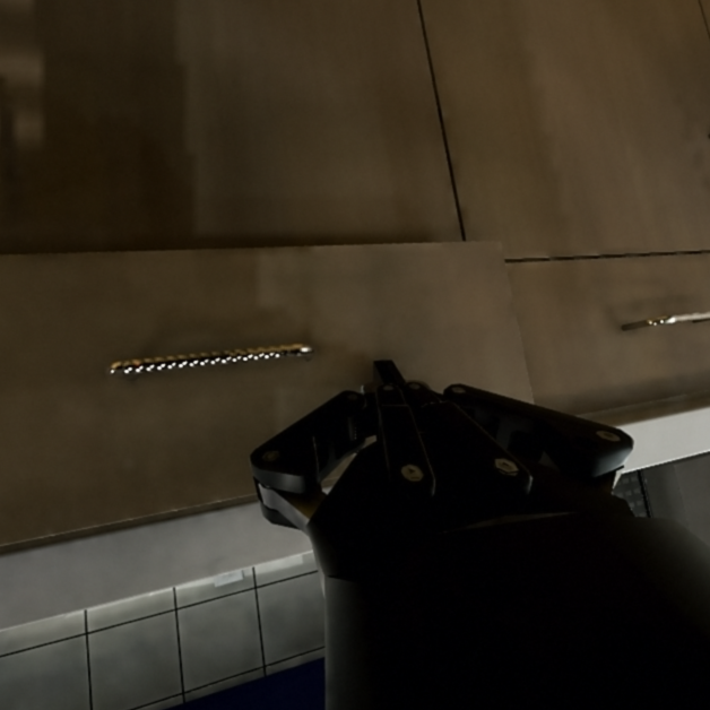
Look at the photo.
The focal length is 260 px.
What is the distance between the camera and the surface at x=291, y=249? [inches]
6.9 inches

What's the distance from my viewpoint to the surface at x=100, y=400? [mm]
124 millimetres

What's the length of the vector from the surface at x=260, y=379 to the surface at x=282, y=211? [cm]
14.7 centimetres

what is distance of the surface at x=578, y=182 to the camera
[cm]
32.6 centimetres

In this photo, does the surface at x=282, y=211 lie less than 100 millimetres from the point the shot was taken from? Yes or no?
no

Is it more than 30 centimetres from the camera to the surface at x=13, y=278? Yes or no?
no

